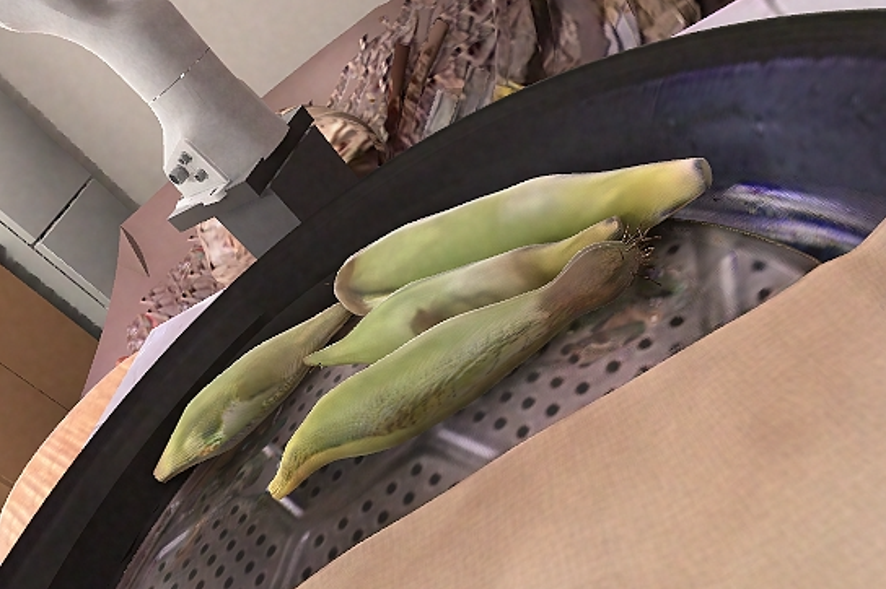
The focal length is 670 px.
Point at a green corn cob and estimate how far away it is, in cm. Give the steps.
Pixel: (238, 410)
Opposite edges: (228, 367), (271, 413)
Span in the image = sqrt((271 - 228)^2 + (413 - 367)^2) = 63 px
Real span ≈ 4.5 cm
Distance from the camera = focal length * real span / span in the image = 670 * 4.5 / 63 = 47.9 cm
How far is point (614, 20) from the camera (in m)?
1.585
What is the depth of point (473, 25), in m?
1.577
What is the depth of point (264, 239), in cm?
98.1
